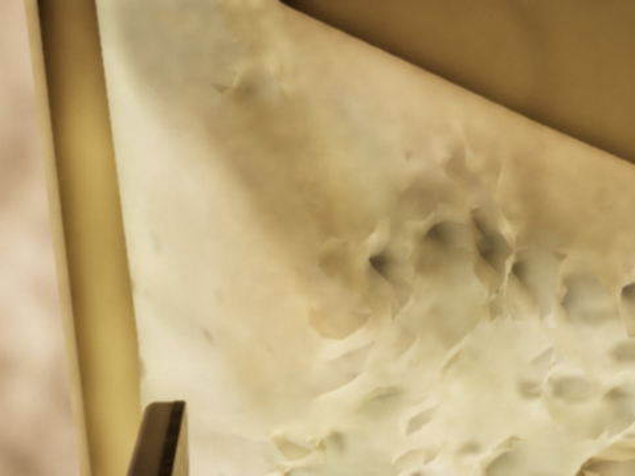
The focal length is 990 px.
deeper object, pixel (580, 406) vs pixel (307, 220) = Pixel (580, 406).
camera-to-pixel (189, 331) distance = 16.9 centimeters.
camera depth of pixel (58, 180) = 18.0 centimeters.
farthest of pixel (106, 362) and pixel (234, 152) = Pixel (106, 362).
depth to pixel (1, 39) = 16.3 centimeters.
pixel (580, 406) distance from pixel (1, 39) = 11.8 centimeters.
